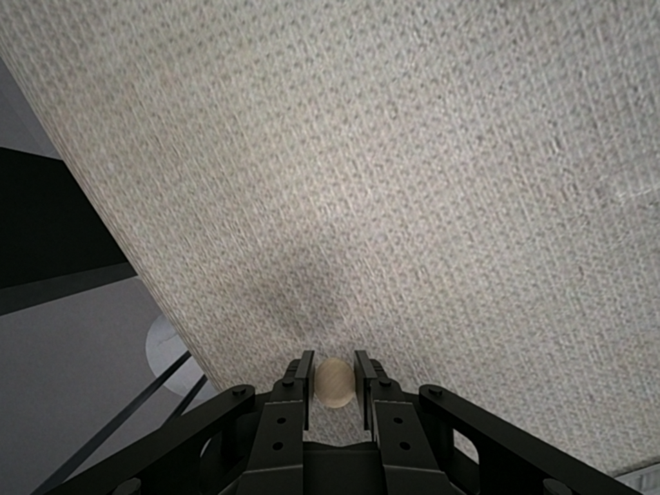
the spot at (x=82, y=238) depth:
252 millimeters
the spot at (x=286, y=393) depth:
85 millimeters
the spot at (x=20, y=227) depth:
206 millimeters
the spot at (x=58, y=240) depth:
229 millimeters
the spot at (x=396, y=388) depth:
88 millimeters
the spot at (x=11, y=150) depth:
225 millimeters
